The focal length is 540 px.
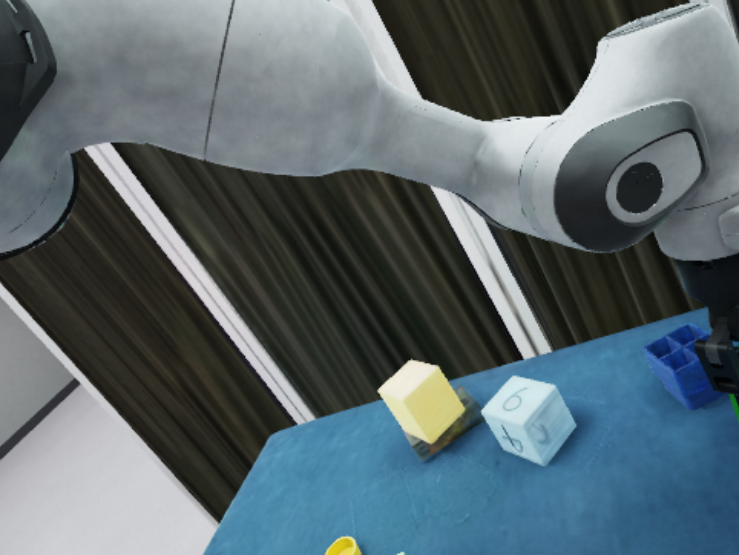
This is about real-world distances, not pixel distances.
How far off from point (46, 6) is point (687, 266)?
0.452 m

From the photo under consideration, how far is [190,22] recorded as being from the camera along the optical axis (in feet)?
0.851

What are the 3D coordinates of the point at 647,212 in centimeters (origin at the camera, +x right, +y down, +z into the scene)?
(18.1, -4.2, 34.6)

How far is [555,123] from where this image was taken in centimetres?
38.7

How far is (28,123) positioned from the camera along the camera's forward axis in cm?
24.2

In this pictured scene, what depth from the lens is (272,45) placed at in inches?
10.65

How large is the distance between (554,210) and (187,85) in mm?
235

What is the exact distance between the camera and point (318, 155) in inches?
12.23

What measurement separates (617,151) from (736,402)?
0.990 ft

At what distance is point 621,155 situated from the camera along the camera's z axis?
0.332 m

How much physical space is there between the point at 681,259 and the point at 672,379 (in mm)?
217

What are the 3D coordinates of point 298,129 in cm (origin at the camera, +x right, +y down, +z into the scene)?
(-3.7, -7.8, 29.0)

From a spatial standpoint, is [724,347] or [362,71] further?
[724,347]

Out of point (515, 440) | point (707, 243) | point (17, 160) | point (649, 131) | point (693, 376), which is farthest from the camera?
point (515, 440)

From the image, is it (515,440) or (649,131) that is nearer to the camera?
(649,131)

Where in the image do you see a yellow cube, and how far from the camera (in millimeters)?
[436,408], 733 millimeters

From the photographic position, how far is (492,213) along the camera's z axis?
1.506ft

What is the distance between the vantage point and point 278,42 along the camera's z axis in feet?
0.890
